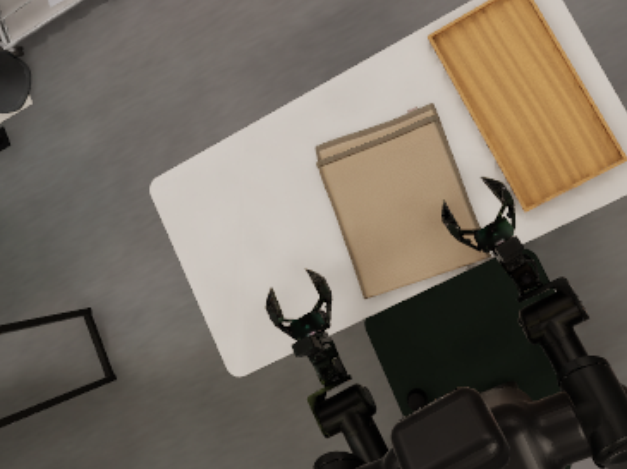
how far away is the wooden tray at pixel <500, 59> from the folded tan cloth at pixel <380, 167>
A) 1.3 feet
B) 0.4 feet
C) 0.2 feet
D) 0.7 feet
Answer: A
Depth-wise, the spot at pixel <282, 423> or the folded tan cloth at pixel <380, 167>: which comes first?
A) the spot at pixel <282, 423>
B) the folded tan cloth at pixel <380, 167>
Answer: B
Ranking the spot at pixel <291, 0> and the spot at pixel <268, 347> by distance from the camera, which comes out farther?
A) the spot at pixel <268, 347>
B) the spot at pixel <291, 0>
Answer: B
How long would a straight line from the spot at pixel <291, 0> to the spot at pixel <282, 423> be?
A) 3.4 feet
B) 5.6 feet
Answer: B
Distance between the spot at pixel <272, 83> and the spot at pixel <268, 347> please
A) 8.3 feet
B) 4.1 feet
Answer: B
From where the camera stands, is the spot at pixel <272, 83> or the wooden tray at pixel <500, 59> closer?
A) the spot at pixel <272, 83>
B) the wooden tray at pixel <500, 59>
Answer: B
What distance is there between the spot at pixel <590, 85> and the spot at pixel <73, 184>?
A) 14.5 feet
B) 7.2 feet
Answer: B
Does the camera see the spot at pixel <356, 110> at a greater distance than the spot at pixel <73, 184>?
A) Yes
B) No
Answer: B
